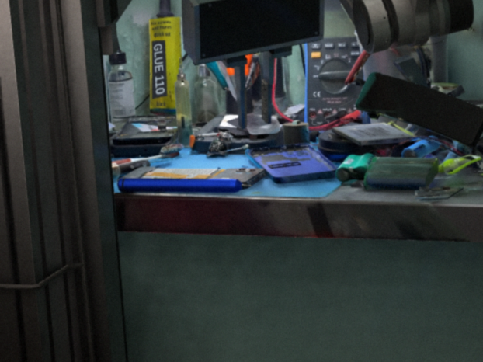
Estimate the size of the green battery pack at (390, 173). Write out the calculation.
True span ≈ 7.9 cm
Edge pixels: (366, 172), (435, 175)
Apparent span = √((435 − 366)² + (175 − 172)²) = 69 px
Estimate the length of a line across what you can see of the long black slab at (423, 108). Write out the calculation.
True span ≈ 4.6 cm
Edge pixels: (417, 126), (430, 88)
Apparent span = √((430 − 417)² + (126 − 88)²) = 40 px
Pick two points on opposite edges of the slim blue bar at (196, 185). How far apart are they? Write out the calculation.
True span ≈ 16.1 cm
Edge pixels: (118, 185), (251, 185)
Apparent span = 251 − 118 = 133 px
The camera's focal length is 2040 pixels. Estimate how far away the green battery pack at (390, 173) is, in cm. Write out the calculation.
Depth = focal length × true span / apparent span = 2040 × 7.9 / 69 = 233.6 cm
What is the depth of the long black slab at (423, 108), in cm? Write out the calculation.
Depth = focal length × true span / apparent span = 2040 × 4.6 / 40 = 234.6 cm
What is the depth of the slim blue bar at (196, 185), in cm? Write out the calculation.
Depth = focal length × true span / apparent span = 2040 × 16.1 / 133 = 246.9 cm
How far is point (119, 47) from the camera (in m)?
2.752
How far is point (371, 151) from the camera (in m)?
2.437
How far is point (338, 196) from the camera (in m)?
2.314
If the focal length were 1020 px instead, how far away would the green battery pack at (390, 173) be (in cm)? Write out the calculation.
Depth = focal length × true span / apparent span = 1020 × 7.9 / 69 = 116.8 cm
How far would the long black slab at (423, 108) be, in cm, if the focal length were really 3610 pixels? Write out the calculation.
Depth = focal length × true span / apparent span = 3610 × 4.6 / 40 = 415.1 cm
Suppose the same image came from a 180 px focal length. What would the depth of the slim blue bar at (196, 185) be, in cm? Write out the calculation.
Depth = focal length × true span / apparent span = 180 × 16.1 / 133 = 21.8 cm
